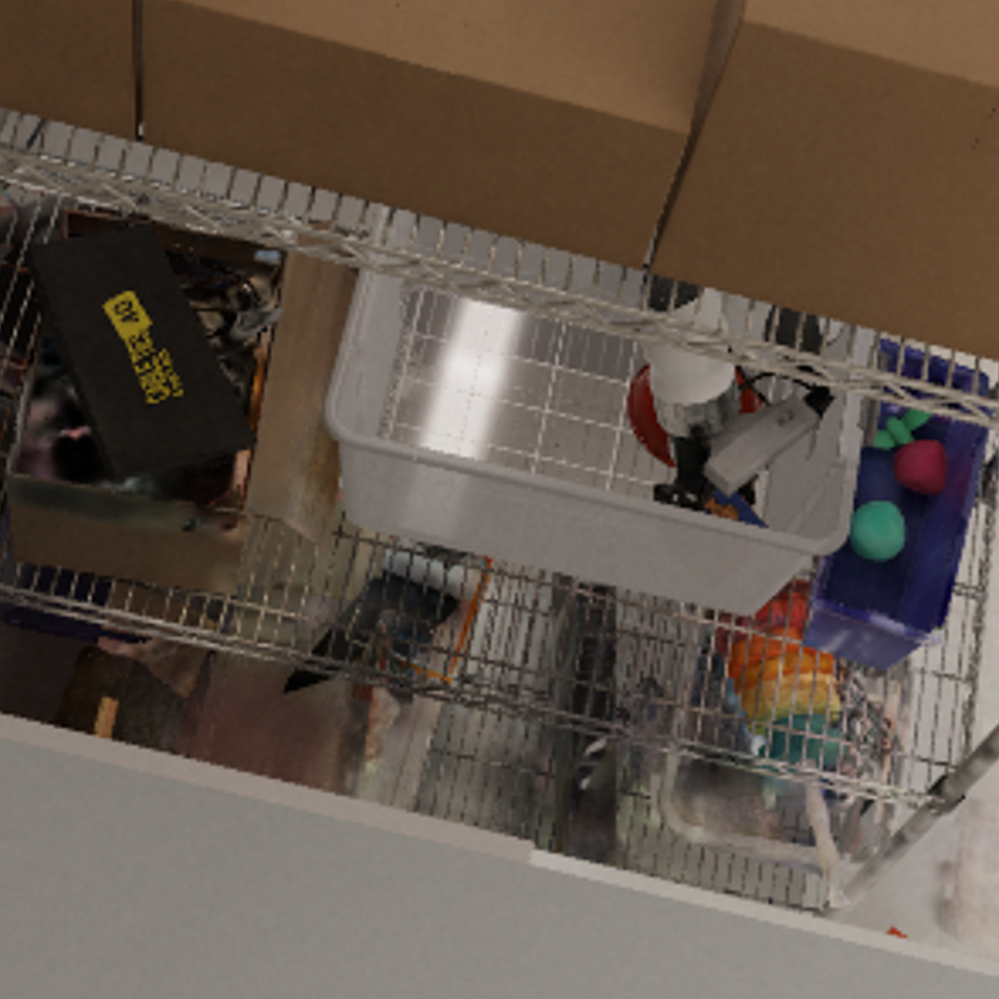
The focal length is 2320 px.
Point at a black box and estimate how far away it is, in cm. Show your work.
Position in the image: (93, 299)
Edges: (94, 234), (184, 463)
Apparent size = sqrt((184 - 94)**2 + (463 - 234)**2) = 246 px
Physical size ~ 25.1 cm
Distance from the camera = focal length * physical size / apparent size = 2320 * 25.1 / 246 = 236.7 cm
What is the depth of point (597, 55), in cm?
160.0
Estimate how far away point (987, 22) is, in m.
1.507
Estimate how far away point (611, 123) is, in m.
1.592
